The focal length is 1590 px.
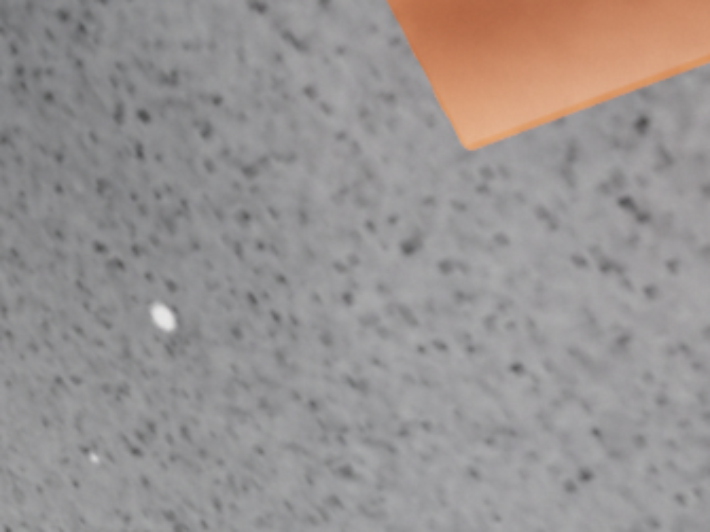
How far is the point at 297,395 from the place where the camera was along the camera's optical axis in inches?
10.91

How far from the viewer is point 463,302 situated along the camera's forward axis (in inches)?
9.65

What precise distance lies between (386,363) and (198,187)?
4.3 cm

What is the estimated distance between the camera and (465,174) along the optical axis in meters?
0.233

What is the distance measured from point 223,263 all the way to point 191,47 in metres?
0.040

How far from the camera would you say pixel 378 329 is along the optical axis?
0.258m

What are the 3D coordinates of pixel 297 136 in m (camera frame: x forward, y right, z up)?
(0.248, -0.009, 0.020)

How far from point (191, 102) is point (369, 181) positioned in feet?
0.114

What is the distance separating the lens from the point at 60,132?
0.280 m

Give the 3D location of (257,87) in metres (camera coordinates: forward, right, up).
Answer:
(0.249, -0.015, 0.028)

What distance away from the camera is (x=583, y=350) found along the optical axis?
23.6 cm

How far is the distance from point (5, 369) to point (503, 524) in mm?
115

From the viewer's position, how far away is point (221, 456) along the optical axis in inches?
11.70

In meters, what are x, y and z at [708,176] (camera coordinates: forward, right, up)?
(0.210, 0.047, 0.012)

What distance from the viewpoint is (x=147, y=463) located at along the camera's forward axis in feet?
1.022

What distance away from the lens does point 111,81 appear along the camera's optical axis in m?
0.267
